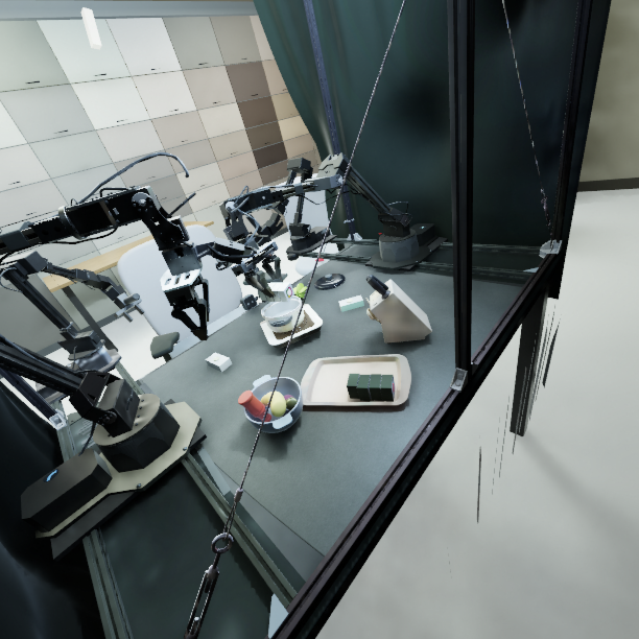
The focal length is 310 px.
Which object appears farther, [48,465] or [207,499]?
[48,465]

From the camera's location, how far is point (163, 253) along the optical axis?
1.554 ft

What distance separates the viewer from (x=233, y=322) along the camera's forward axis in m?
1.042

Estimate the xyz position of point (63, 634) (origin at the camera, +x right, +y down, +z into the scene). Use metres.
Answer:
(-0.325, 0.400, 0.379)

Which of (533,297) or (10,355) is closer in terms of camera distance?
(10,355)

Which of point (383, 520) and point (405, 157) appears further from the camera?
point (405, 157)

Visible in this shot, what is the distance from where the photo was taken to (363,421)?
0.566 meters

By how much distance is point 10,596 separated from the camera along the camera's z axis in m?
0.302

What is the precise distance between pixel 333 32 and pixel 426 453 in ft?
4.180

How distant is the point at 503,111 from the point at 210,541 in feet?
3.738

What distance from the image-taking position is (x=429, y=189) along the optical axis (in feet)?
3.620

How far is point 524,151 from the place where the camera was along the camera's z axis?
0.829 m

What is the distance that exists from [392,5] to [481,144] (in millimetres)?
459

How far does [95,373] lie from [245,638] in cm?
47.1

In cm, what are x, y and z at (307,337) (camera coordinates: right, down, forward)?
(-3.3, 5.2, 84.9)

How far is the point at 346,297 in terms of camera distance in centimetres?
99.3

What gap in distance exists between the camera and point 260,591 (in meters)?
0.385

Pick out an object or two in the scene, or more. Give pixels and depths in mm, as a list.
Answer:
- tray [326,386]: 664 mm
- knife block [405,324]: 697 mm
